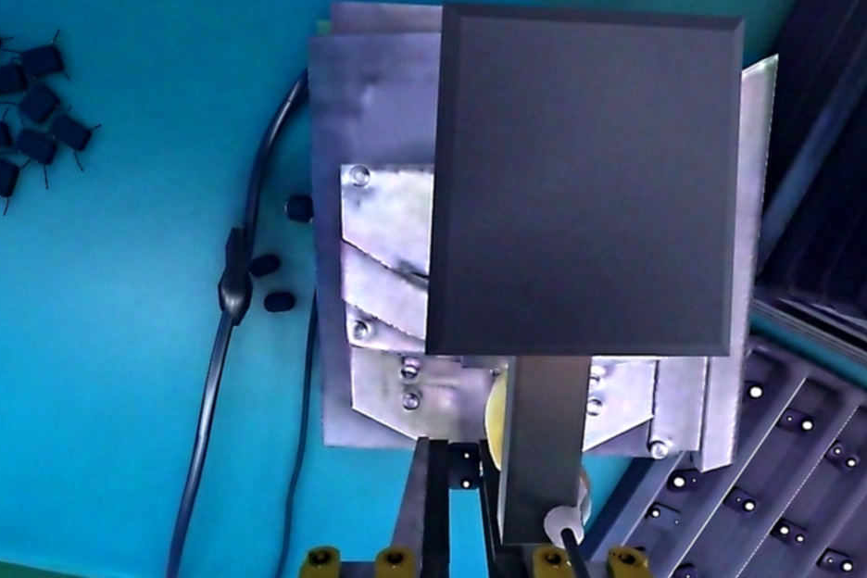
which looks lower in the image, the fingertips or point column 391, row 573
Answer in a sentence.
Point column 391, row 573 is lower in the image.
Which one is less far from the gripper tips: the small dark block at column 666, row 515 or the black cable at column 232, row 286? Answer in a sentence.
Pretty sure it's the black cable.
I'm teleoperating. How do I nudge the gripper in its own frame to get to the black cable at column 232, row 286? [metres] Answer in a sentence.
You'd move 0.112 m to the left, 0.059 m up and 0.066 m forward.
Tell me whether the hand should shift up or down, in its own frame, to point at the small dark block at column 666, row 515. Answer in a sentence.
In the gripper frame, the vertical direction toward the small dark block at column 666, row 515 is down.
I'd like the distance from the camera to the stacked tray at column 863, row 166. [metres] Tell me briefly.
Estimated at 0.202 m.
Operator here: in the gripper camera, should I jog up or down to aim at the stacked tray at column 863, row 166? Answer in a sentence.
Camera frame says up.
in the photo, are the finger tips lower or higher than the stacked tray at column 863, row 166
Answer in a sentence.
In the photo, the finger tips appear lower than the stacked tray at column 863, row 166.
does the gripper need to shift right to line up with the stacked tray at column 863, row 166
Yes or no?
yes
